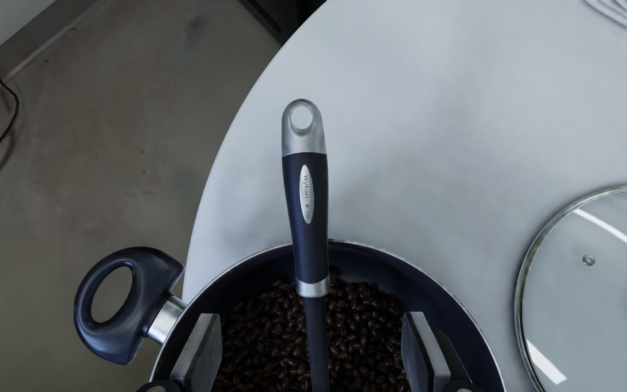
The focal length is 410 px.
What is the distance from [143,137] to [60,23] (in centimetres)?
43.4

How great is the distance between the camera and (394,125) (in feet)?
1.37

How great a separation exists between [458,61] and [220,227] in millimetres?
295

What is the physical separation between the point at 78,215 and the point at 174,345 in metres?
1.18

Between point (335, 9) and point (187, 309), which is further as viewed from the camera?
point (335, 9)

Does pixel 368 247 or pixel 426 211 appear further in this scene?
pixel 426 211

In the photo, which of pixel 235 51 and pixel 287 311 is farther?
pixel 235 51

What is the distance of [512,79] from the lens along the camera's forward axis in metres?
0.42

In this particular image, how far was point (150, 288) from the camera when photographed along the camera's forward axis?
0.950ft

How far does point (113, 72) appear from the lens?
1228 millimetres

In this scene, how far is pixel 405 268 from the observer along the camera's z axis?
31.8 centimetres

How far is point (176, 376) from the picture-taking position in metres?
0.12

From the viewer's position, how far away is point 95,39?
1.25m

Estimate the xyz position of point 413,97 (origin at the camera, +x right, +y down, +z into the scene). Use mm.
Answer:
(101, -100, 421)

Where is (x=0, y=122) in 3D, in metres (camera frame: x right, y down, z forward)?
(-0.916, -0.214, 1.212)

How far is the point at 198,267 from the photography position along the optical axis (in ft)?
1.31

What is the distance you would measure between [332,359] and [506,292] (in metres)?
0.17
